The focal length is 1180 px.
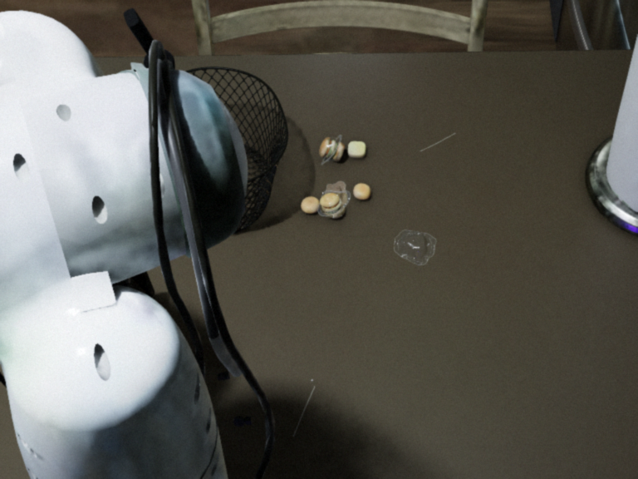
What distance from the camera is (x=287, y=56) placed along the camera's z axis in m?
1.595

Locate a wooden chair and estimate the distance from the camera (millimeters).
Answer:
(281,18), 1792 millimeters

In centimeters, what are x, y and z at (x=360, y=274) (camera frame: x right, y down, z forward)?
(4.9, 4.1, 136.9)

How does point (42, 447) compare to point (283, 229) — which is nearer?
point (42, 447)

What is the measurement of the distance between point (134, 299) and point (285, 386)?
679mm

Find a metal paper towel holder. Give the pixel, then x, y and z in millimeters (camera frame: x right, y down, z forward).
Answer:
[594, 172], at (334, -81, 1429)

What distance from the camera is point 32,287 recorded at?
1.963 ft

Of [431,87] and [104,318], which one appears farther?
[431,87]

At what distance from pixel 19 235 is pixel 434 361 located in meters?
0.773

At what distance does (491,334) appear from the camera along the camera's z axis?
1.313 m

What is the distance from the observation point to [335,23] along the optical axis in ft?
5.927

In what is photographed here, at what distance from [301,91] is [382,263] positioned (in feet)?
0.983

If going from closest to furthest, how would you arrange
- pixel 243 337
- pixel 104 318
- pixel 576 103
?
pixel 104 318 < pixel 243 337 < pixel 576 103

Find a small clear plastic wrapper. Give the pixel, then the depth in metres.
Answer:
(416, 251), 1.371 metres

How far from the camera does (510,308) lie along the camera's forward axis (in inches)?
52.49

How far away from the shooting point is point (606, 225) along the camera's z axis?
1.402 meters

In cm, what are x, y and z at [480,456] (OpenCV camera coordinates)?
(16.8, 22.6, 122.2)

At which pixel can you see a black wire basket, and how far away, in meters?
(277,151), 1.406 meters

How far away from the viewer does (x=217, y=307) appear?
0.594 metres

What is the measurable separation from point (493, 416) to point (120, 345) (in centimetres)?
73.1

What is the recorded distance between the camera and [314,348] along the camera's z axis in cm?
130.9
